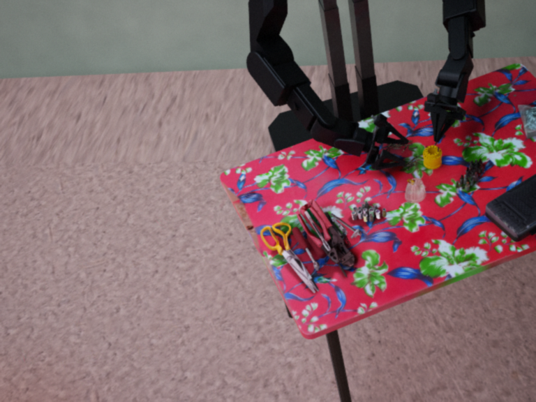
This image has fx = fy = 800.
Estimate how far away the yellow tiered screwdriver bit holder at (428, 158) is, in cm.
223.3
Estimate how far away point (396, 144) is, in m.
2.263
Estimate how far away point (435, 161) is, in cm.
216.0
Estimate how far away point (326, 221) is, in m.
2.081
